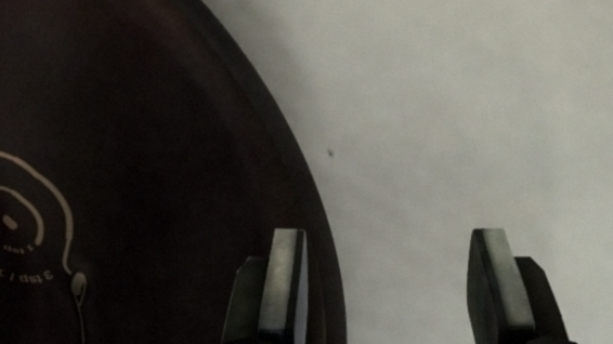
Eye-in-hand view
Input: For a student exercise: find the displacement, in the gripper frame, from the fingertips to the point at (66, 4).
Output: 0.111 m to the left; 0.020 m up; 0.134 m forward
Input: For a student exercise: find the displacement, in the gripper frame, from the fingertips to the point at (352, 275).
Output: 0.007 m to the left; 0.078 m down; 0.103 m forward
